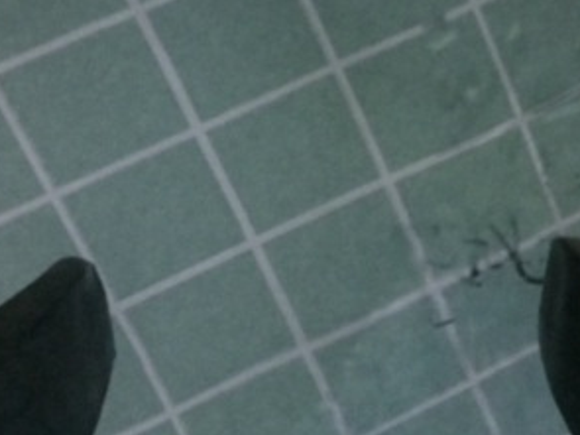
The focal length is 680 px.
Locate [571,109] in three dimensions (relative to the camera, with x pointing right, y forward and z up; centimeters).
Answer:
(9.2, 21.3, 3.6)

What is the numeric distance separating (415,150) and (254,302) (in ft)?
0.235

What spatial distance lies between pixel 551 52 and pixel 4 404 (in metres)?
0.189

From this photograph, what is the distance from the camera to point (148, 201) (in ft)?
0.703

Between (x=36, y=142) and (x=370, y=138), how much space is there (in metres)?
0.101

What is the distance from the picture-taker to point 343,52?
20.6 centimetres

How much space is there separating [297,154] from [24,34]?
8.7 centimetres

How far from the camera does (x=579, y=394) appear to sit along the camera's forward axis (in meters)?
0.102

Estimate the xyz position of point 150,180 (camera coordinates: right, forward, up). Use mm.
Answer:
(-42, 213, 12)

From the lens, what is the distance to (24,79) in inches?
8.05

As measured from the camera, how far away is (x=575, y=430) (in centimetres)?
10.5

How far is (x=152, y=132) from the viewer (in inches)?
8.28

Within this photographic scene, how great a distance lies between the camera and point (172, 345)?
0.224m

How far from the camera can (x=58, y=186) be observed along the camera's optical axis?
0.211 metres

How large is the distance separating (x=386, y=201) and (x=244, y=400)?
0.080 m

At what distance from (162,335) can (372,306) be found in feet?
0.224

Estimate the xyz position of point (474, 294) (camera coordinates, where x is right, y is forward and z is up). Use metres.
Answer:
(0.062, 0.223, -0.025)

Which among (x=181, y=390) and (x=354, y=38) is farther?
(x=181, y=390)

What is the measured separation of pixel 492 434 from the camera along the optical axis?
23.8cm
